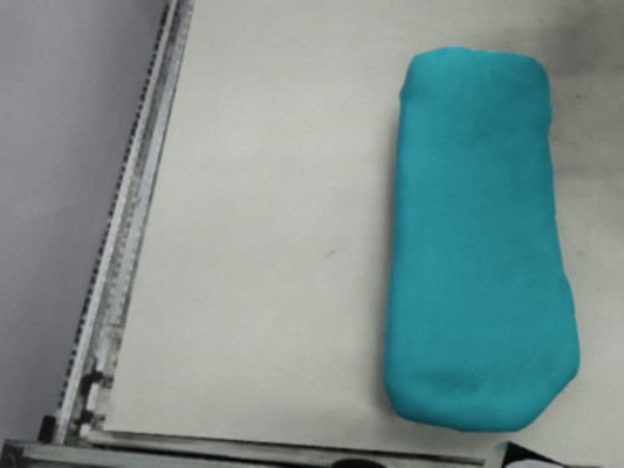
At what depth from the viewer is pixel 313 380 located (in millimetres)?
367

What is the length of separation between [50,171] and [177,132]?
0.109 m

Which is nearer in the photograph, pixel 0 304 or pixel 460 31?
pixel 0 304

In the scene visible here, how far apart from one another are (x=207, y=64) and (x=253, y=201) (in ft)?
0.521

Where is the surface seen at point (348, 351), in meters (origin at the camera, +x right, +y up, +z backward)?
(0.025, -0.080, -0.372)

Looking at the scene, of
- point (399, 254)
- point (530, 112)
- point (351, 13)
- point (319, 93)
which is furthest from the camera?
point (351, 13)

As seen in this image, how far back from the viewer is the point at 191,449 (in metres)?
0.374

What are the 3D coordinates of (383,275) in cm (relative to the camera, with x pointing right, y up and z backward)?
(5.1, -3.0, -39.1)

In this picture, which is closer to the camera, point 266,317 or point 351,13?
point 266,317

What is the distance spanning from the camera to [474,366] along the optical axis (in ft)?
1.006

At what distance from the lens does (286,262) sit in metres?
0.408

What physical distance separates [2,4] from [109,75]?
0.141 metres

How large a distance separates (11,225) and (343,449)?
28.4 centimetres

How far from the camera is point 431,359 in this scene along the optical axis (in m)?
0.309

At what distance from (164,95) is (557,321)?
0.387m

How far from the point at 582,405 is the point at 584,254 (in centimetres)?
10.0

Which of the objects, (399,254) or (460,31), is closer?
(399,254)

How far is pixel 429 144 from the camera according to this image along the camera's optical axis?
1.236 feet

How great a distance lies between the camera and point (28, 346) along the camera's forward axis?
40.7cm

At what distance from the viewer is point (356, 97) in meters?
0.462

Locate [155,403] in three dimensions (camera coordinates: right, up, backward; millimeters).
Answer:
(-110, -118, -378)

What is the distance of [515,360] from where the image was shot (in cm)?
30.7

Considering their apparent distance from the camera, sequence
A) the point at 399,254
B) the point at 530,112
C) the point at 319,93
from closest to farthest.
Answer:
the point at 399,254 < the point at 530,112 < the point at 319,93
